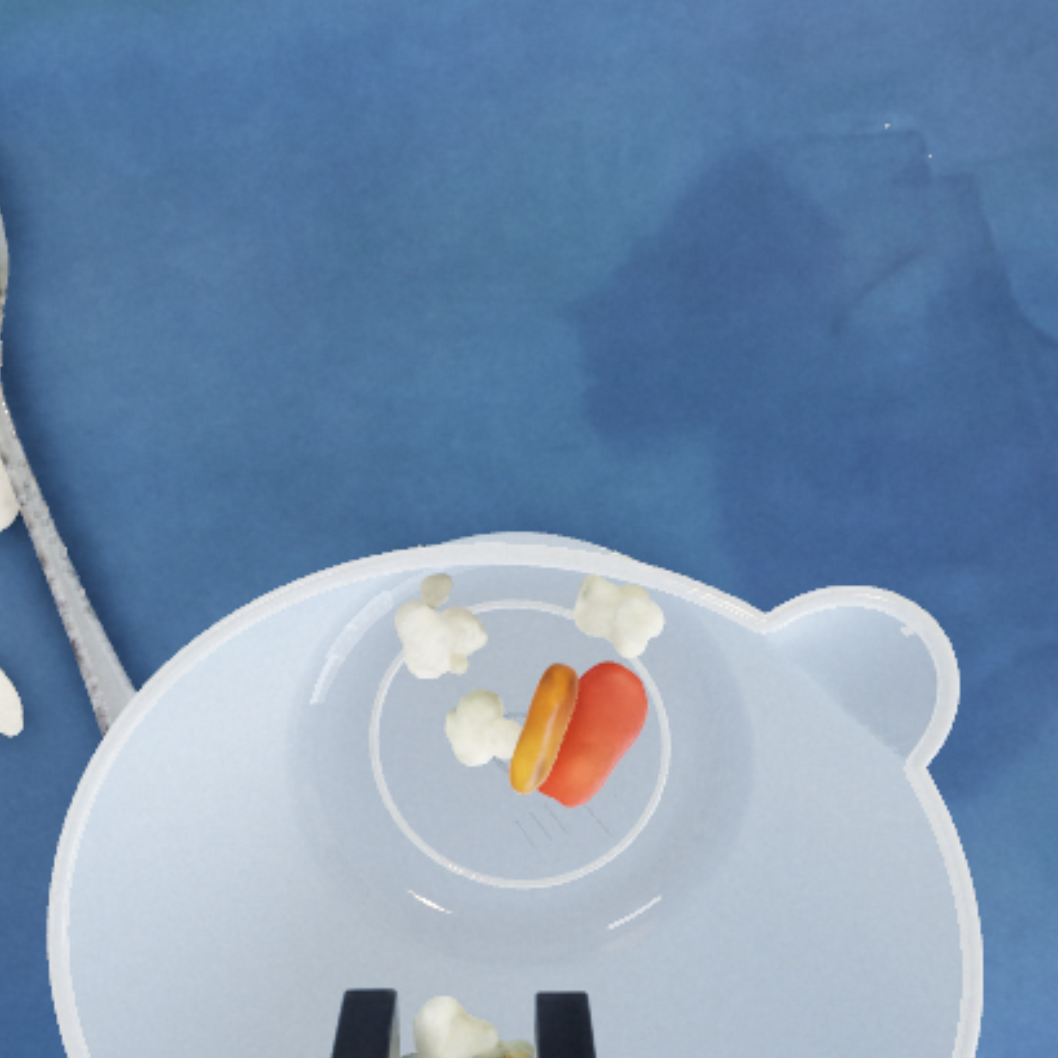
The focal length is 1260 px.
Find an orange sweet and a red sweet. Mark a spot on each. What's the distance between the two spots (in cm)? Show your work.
Orange sweet: pixel (525, 757), depth ≈ 27.9 cm
Red sweet: pixel (594, 749), depth ≈ 28.8 cm
Offset across the image ≈ 1.6 cm
Depth offset = 28.8 − 27.9 = 0.9 cm
Distance = √(offset across the image² + depth offset²) = √(1.6² + 0.9²) = 1.8 cm
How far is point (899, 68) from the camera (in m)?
0.270
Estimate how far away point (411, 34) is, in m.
0.269
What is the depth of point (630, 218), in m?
0.276
